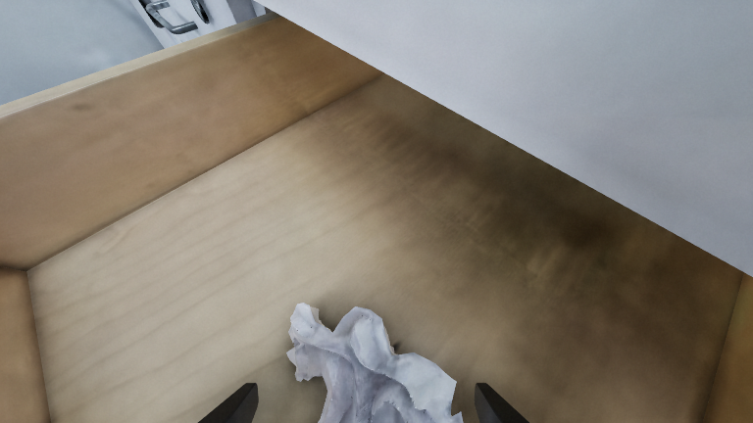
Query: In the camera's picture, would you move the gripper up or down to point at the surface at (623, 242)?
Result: up
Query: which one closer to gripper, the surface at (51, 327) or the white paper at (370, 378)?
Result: white paper
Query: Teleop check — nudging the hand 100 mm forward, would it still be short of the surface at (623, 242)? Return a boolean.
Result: False
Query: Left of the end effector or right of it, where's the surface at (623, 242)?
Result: right
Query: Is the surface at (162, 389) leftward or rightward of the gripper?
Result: left
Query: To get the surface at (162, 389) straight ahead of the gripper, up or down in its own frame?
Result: down
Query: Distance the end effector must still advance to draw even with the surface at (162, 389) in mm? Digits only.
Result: 29
